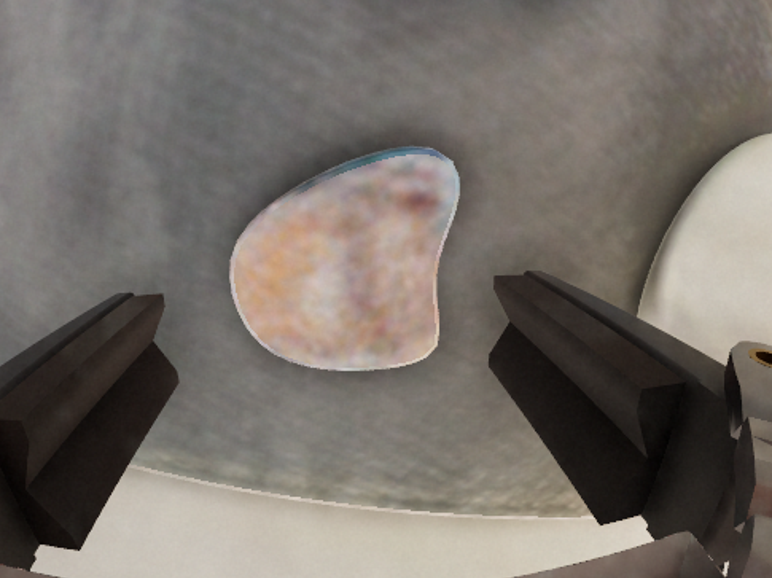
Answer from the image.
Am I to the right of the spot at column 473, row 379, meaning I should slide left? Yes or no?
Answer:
No.
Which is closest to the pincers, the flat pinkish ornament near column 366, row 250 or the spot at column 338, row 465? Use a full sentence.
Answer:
Among the flat pinkish ornament near column 366, row 250 and the spot at column 338, row 465, the end effector's fingertips are closer to the flat pinkish ornament near column 366, row 250.
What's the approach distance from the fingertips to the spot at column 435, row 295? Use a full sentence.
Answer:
The axial distance from the jaws to the spot at column 435, row 295 is 0.01 metres.
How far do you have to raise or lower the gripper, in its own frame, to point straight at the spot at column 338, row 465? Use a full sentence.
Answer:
In the end effector's frame, the vertical correction needed to align with the spot at column 338, row 465 is 0.06 metres down.
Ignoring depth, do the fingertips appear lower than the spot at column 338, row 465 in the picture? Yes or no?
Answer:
No.
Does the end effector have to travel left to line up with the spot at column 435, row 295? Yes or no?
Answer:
No.
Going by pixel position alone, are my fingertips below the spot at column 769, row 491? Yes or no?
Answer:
No.
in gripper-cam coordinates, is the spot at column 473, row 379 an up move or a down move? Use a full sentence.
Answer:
Judging by the wrist camera, the tool tip reaches alignment with the spot at column 473, row 379 by moving down.
